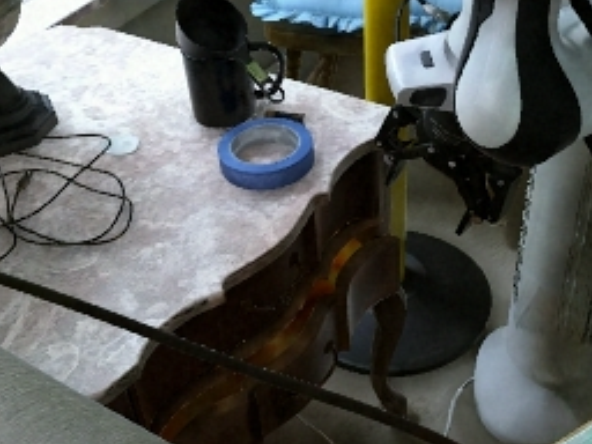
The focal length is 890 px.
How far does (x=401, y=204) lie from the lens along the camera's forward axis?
1449 millimetres

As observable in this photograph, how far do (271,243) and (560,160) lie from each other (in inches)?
15.69

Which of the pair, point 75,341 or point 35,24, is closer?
point 75,341

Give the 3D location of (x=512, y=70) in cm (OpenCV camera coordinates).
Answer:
(15.0, -10.6, 64.7)

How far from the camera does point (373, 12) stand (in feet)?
4.047

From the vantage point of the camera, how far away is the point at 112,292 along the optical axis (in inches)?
34.57

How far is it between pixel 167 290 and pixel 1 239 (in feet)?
0.732

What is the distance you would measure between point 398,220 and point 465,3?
72.2cm

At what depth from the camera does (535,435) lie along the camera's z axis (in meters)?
1.341

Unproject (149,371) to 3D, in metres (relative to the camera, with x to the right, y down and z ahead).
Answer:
(-0.146, 0.149, 0.871)

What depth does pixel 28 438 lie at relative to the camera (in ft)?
1.888

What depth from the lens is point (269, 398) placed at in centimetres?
98.4

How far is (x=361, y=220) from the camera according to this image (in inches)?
44.20

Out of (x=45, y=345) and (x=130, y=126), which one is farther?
(x=130, y=126)

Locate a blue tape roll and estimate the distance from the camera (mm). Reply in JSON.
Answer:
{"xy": [248, 176], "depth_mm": 977}

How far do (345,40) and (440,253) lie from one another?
41.7 centimetres

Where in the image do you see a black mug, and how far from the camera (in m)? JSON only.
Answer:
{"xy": [227, 82], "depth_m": 1.050}

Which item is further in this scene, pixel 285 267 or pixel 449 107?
pixel 285 267

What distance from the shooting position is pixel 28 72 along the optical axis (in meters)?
1.255
